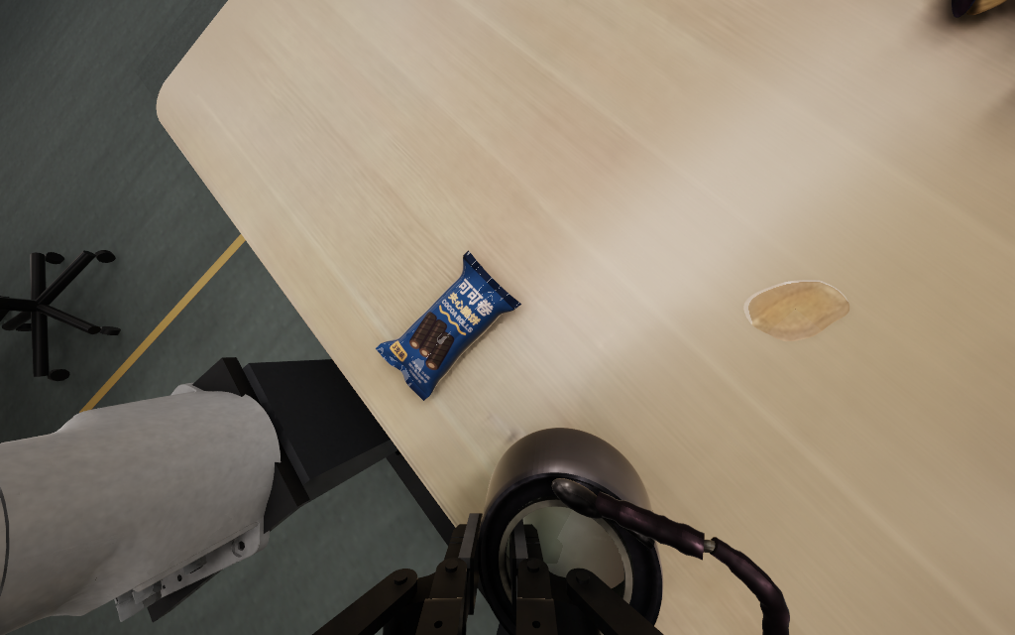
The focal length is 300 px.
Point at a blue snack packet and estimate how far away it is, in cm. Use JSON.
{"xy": [465, 311], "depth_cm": 24.5}
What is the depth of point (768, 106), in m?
0.240
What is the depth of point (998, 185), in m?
0.205
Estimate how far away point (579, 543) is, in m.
0.177
